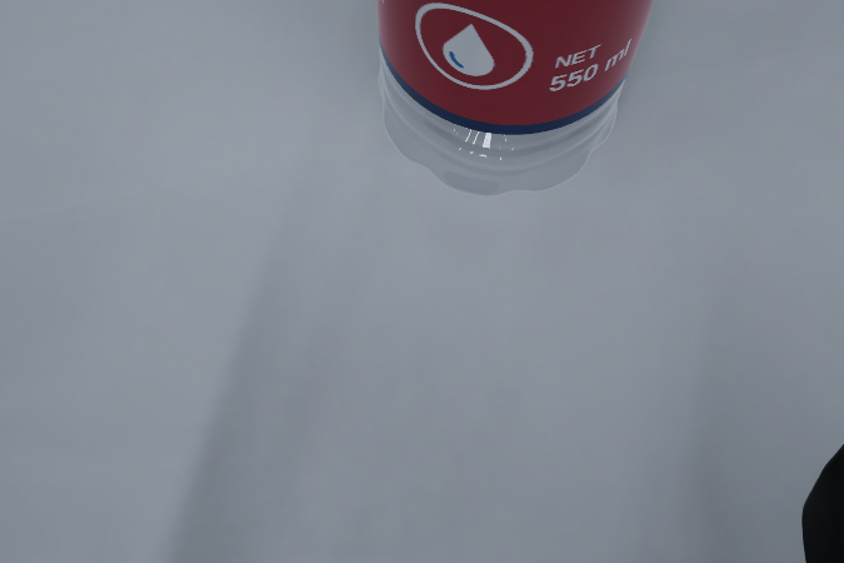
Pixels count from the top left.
Operator: Quick check: fingertips to the spot at pixel column 58, row 187, along the approach axis, how far?
A) 13.7 centimetres
B) 24.8 centimetres
Robot: A)
Operator: How far is the spot at pixel column 554, row 245 in front of your fingers, counting only the gripper's forward direction?
A) 7.2 centimetres
B) 11.8 centimetres
Robot: B)
Operator: Is the gap between the fingertips and the spot at pixel column 41, row 50 smaller than 50 centimetres?
A) No
B) Yes
Robot: B)
Operator: How far do the fingertips need to slide left or right to match up with the spot at pixel column 554, row 245?
A) right by 4.7 centimetres
B) left by 4.7 centimetres
Robot: A)
